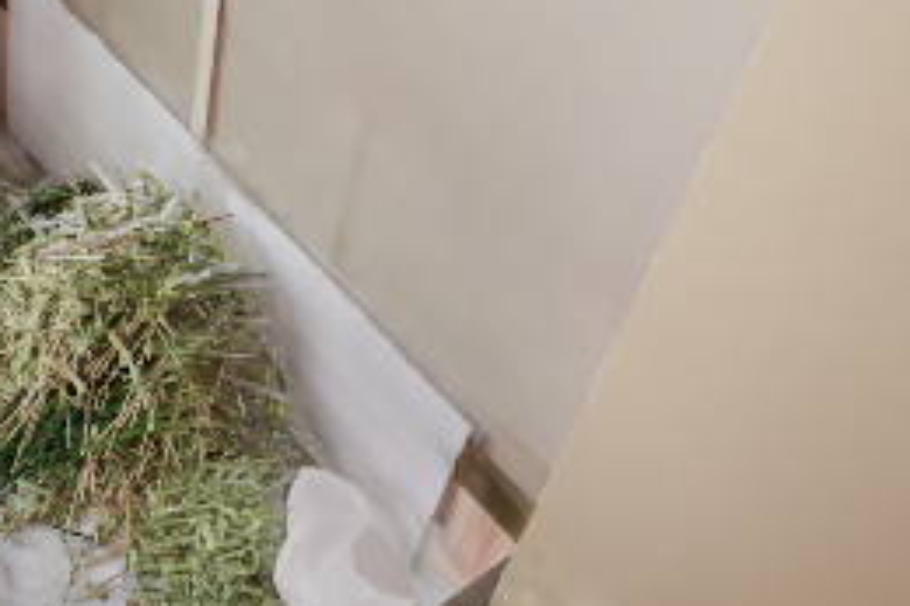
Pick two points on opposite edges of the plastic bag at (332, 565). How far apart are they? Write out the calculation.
True size ≈ 19.3 cm
Edge pixels: (283, 601), (392, 522)
Size in pixels = √((392 − 283)² + (601 − 522)²) = 135 px
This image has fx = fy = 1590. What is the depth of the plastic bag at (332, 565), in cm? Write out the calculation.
Distance = focal length × true size / size in pixels = 1590 × 19.3 / 135 = 227.3 cm
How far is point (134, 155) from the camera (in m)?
2.406
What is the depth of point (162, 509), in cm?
228.8
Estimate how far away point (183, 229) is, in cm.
228.4
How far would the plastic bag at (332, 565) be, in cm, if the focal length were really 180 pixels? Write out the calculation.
Distance = focal length × true size / size in pixels = 180 × 19.3 / 135 = 25.7 cm
